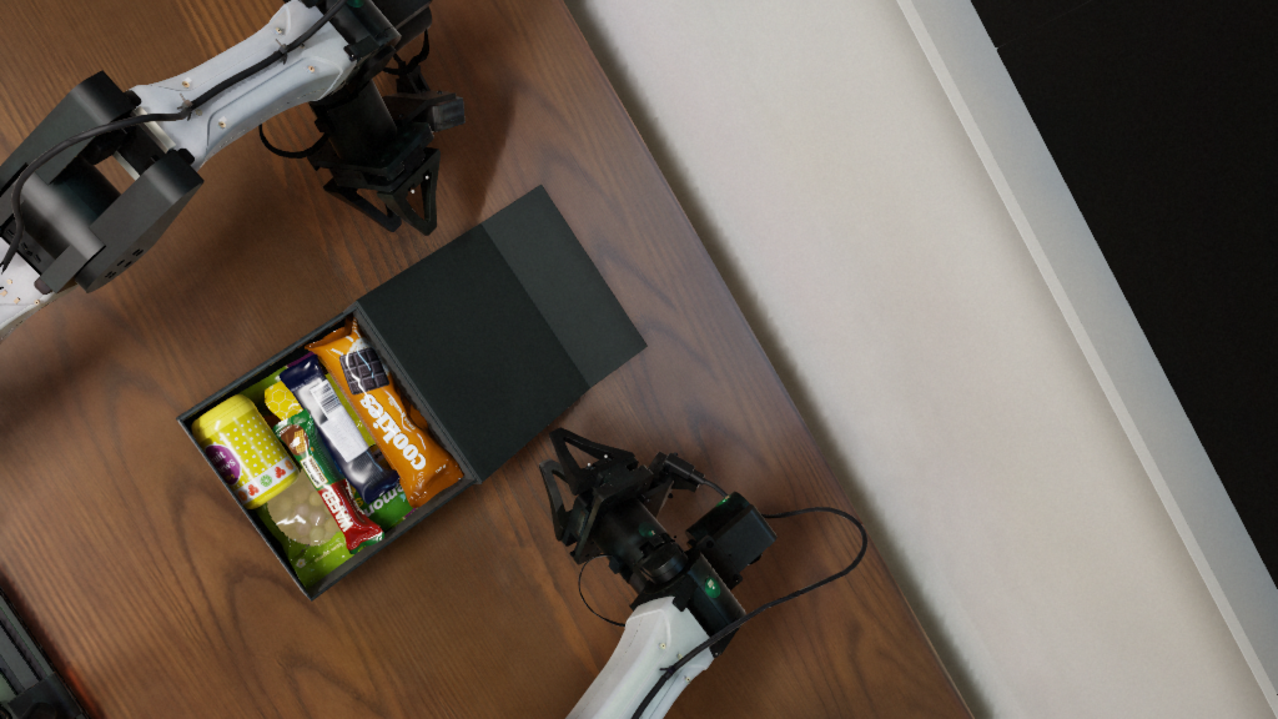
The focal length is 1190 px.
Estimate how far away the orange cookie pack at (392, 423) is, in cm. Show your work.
Real size ≈ 17.5 cm
Opposite edges: (331, 333), (439, 491)
Size in the image = √((439 − 331)² + (491 − 333)²) = 191 px
Distance = focal length × real size / size in the image = 1190 × 17.5 / 191 = 109.0 cm
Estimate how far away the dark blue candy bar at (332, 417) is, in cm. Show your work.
Real size ≈ 14.2 cm
Opposite edges: (296, 364), (384, 494)
Size in the image = √((384 − 296)² + (494 − 364)²) = 157 px
Distance = focal length × real size / size in the image = 1190 × 14.2 / 157 = 107.6 cm
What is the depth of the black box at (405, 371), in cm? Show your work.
Real size ≈ 20.1 cm
Opposite edges: (357, 299), (480, 484)
Size in the image = √((480 − 357)² + (484 − 299)²) = 222 px
Distance = focal length × real size / size in the image = 1190 × 20.1 / 222 = 107.7 cm
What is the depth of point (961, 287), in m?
1.060
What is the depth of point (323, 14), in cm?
88.0
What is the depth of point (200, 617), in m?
1.078
